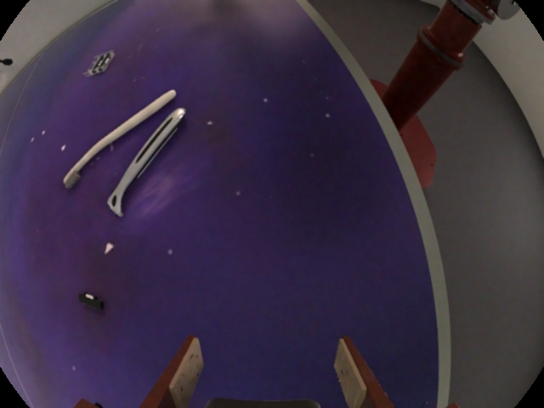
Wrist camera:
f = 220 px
The gap from the gripper tips to the silver razor handle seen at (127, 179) is around 19.5 cm.
The three-part move needed to put the fingertips on the white toothbrush is 17.1 cm to the left, 16.2 cm up and 10.9 cm forward.
The gripper's remaining advance to be level with the black bar seen at (88, 302) is 6.0 cm.
The TCP must translate sideways to align with the black bar seen at (88, 302), by 19.6 cm to the left.
Centering the claw on point (123, 190) means moving it 14.5 cm to the left and 9.2 cm up.
To center on point (73, 179), the arm must translate left.
